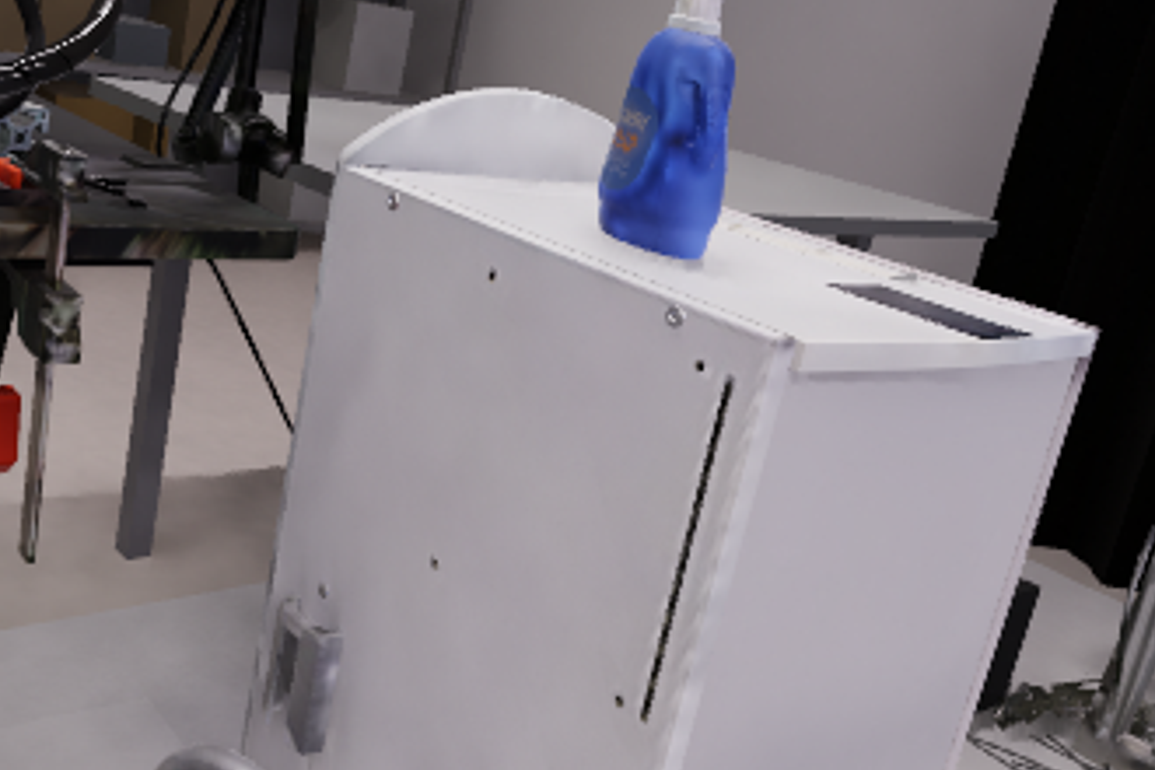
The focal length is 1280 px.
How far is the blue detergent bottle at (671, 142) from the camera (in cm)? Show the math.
Actual size ≈ 10.4 cm
Edge pixels: (647, 251), (696, 31)
Size in the image = sqrt((696 - 647)^2 + (251 - 31)^2) = 225 px
Depth = focal length * actual size / size in the image = 1280 * 10.4 / 225 = 59.2 cm
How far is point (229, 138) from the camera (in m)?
0.91
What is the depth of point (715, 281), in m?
0.57
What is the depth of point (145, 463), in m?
1.88
